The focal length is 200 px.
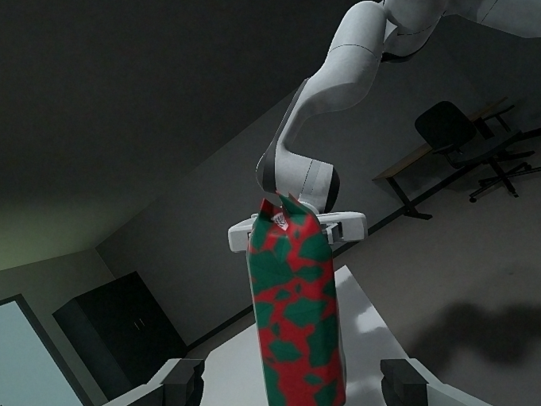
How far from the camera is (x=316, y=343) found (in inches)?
6.09

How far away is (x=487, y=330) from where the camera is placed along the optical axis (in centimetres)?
92.5

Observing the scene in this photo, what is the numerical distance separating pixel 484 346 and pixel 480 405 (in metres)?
1.444

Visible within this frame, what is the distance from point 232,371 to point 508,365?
117.2cm

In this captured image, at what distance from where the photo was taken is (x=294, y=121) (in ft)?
1.355

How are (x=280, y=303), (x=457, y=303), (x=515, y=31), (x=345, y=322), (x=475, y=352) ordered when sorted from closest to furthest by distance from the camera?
(x=280, y=303) < (x=515, y=31) < (x=345, y=322) < (x=475, y=352) < (x=457, y=303)

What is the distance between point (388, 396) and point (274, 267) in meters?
0.100

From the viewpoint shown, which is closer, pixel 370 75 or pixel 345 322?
pixel 370 75

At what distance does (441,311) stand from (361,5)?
1637 mm

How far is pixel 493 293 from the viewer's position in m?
1.061

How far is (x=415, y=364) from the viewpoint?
0.076 m

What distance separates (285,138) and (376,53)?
0.758 feet

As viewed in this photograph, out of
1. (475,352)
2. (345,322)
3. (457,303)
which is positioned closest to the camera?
(345,322)

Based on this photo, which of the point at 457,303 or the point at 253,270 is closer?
the point at 253,270

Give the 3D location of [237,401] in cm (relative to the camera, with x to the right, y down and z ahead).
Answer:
(-8.1, 53.9, 53.0)

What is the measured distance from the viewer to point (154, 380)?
0.074m

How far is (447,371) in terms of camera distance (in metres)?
0.893

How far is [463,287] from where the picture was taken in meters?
1.222

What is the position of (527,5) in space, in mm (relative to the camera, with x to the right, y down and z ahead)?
(420, -320, 299)

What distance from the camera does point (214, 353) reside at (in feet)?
3.019

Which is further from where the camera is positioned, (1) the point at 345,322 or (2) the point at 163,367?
(1) the point at 345,322

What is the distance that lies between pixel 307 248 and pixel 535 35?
0.566 meters

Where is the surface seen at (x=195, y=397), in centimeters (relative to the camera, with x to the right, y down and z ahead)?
(-2.9, 7.9, 8.1)
